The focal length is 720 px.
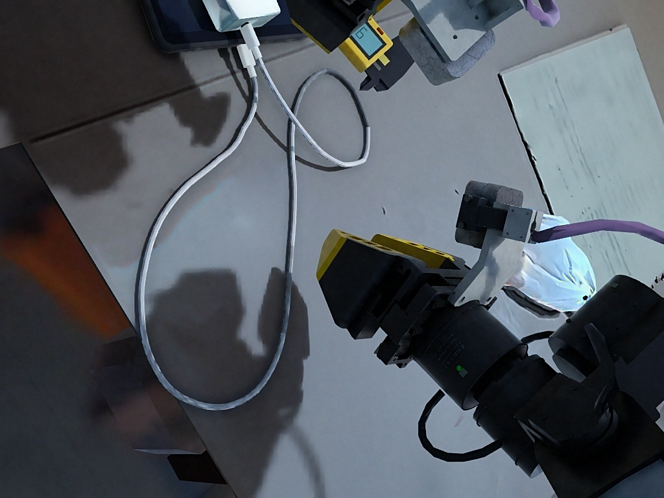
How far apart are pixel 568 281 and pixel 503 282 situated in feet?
1.096

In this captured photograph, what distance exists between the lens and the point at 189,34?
0.545 meters

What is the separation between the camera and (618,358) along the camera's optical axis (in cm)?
39.5

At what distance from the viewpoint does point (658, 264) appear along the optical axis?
1.006 meters

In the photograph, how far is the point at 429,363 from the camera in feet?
1.491

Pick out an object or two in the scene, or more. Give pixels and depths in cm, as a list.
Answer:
- white charging cable (293, 114): 58.1 cm
- white usb plug (253, 45): 56.5 cm

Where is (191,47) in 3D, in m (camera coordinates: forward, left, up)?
(0.545, 0.106, 0.153)

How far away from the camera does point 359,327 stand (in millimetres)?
458

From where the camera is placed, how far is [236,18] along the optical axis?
0.547m

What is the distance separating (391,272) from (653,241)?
69.5 cm

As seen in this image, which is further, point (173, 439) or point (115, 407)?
point (115, 407)

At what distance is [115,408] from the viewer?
1237mm

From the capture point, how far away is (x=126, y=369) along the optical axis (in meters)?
1.141

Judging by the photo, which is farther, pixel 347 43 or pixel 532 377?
pixel 347 43

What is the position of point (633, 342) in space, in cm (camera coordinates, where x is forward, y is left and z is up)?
(40.8, -17.1, -5.3)

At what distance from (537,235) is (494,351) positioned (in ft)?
0.243

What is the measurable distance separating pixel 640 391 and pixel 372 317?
160 millimetres
